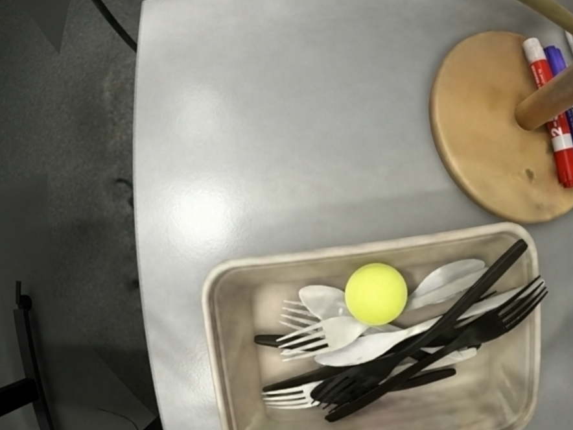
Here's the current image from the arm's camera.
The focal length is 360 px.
Q1. Is distance camera to the black plastic fork near 371,375 smaller than 47 centimeters? Return a boolean.
A1. True

Q2. What depth would a depth sensor at the camera report for the white plastic fork near 309,388?
A2. 24.0 centimeters.

Q3. Give the depth of the yellow ball near 382,288 relative to the camera.
A3. 20.4 centimeters.

Q4. From the yellow ball near 382,288, how far is point 273,399?
A4. 13.1 centimeters.

